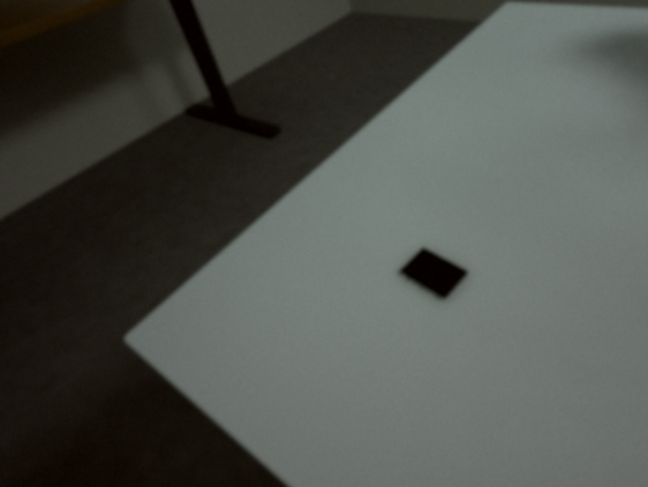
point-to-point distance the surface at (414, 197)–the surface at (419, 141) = 8.0 centimeters
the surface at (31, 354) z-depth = 130.6 centimeters
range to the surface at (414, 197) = 31.5 centimeters
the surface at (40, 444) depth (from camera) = 109.7 centimeters
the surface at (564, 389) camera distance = 19.5 centimeters
